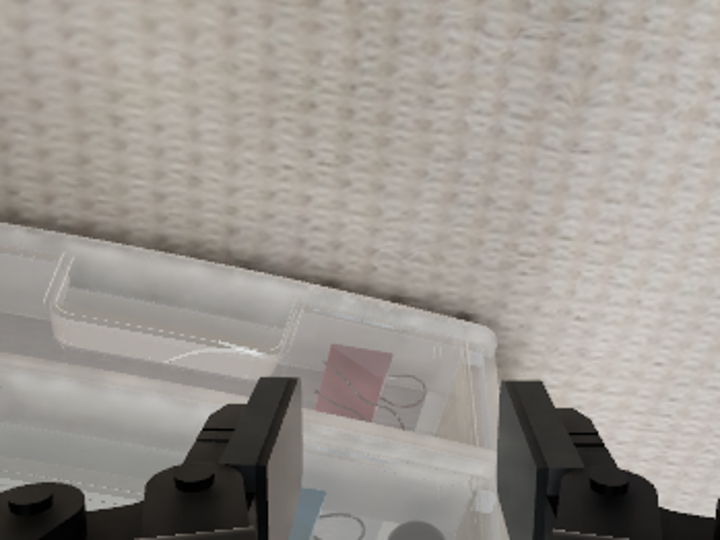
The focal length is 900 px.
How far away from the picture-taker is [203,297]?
0.988ft

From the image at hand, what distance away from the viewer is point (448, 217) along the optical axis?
0.29m

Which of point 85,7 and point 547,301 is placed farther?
point 547,301

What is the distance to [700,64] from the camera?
0.26m

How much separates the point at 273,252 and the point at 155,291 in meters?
0.04

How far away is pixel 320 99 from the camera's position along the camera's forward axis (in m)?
0.27

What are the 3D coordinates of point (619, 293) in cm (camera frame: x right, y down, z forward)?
(8.9, 0.8, 30.3)

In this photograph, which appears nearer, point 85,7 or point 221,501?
point 221,501

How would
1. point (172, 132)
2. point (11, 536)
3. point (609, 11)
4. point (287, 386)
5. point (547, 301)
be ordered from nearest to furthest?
point (11, 536)
point (287, 386)
point (609, 11)
point (172, 132)
point (547, 301)

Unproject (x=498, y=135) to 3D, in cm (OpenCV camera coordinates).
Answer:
(4.2, -4.1, 27.2)

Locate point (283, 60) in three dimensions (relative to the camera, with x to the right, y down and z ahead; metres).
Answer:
(-0.022, -0.060, 0.260)

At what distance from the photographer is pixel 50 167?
284 mm

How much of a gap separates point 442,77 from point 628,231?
3.21 inches

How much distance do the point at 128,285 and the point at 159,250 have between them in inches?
0.60

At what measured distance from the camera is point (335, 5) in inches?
9.86

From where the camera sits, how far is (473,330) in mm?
304

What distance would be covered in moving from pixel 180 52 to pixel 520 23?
0.318 feet

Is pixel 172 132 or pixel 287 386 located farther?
pixel 172 132

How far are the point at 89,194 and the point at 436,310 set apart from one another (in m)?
0.12

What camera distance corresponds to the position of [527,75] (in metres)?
0.26

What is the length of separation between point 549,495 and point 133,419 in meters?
0.16

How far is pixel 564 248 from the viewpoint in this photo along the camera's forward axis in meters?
0.29

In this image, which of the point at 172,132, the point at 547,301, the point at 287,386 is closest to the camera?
the point at 287,386
